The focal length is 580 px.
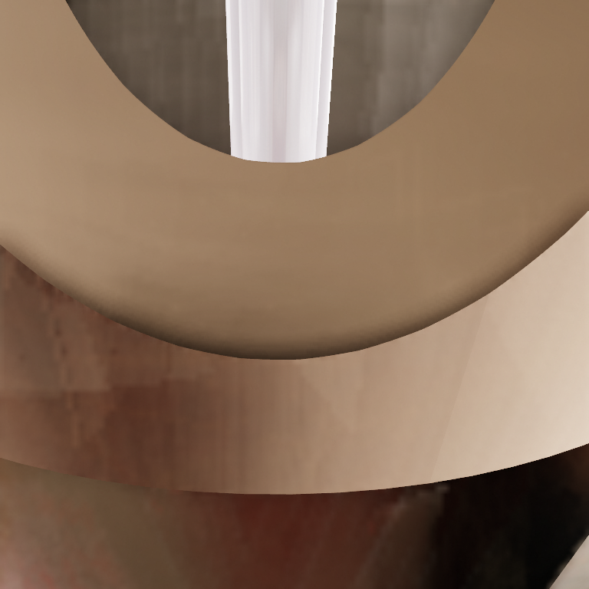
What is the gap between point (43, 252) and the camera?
0.021 meters

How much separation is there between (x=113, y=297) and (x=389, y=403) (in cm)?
1.1

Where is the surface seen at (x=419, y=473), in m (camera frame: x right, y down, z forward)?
(0.005, 0.007, 0.023)

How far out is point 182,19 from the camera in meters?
0.076

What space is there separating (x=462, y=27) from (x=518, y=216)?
61 millimetres

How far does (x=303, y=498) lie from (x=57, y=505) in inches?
0.43

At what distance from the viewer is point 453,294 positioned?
2.2 cm

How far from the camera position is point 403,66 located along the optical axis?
0.255 ft

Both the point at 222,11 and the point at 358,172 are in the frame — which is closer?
the point at 358,172

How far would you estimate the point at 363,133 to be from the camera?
0.279ft

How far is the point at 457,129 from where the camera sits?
0.69 inches

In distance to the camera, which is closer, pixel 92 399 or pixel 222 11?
pixel 92 399

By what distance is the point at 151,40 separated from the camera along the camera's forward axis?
7.5cm

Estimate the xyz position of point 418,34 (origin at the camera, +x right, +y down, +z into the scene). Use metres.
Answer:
(0.016, -0.033, 0.075)

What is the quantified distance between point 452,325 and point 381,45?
6.9 centimetres

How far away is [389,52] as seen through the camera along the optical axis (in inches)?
3.06

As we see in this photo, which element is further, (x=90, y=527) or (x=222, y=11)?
(x=222, y=11)

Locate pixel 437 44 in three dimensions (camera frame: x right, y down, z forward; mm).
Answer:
(18, -32, 74)

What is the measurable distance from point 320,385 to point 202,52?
0.234 feet

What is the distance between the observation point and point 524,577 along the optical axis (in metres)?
0.036
